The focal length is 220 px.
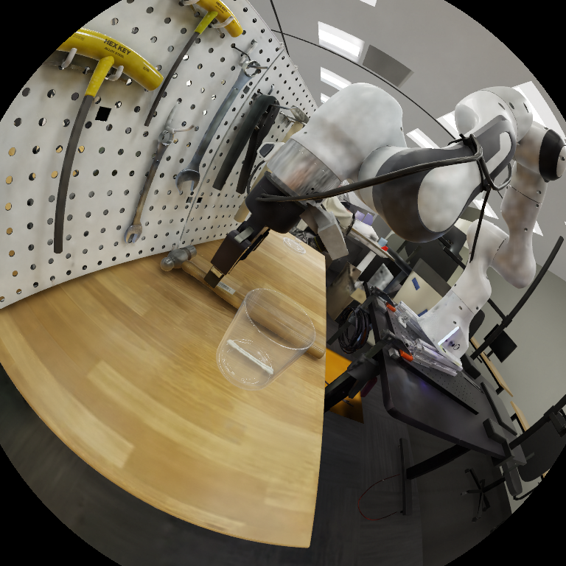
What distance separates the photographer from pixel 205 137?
233mm

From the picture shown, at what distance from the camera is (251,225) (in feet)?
0.87

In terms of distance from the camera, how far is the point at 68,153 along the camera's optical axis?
0.10 metres

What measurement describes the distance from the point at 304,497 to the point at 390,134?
428mm

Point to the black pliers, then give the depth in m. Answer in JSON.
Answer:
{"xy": [257, 121], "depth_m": 0.293}

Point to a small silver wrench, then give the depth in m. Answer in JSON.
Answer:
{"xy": [136, 230], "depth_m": 0.260}

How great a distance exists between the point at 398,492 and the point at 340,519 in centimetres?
53.4

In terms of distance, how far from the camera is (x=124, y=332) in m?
0.21

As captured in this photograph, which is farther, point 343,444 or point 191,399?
point 343,444

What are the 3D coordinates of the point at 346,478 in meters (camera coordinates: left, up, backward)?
(-0.336, -1.043, -0.842)

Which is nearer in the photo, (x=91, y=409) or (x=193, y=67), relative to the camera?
(x=91, y=409)

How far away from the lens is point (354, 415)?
127.6cm

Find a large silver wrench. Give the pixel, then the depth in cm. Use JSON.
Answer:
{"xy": [191, 175], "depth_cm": 26.1}

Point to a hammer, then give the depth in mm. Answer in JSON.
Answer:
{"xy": [168, 263], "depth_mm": 313}

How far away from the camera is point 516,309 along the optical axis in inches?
25.73

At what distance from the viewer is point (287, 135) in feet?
1.24

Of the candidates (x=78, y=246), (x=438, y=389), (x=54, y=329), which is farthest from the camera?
(x=438, y=389)

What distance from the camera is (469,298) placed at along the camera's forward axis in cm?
45.0

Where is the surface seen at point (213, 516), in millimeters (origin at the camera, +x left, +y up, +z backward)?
(60, -199, -110)

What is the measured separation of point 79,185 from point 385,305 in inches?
30.59

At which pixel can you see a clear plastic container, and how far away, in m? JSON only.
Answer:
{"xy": [267, 323], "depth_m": 0.293}

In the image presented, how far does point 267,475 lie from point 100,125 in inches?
15.15
